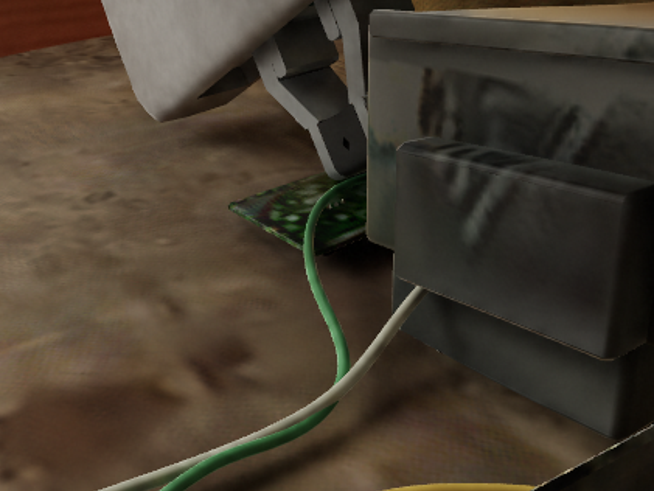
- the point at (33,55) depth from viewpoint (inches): 17.7
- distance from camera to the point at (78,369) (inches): 7.0
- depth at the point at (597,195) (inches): 5.1
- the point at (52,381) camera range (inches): 6.9
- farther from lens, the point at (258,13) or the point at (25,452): point at (258,13)
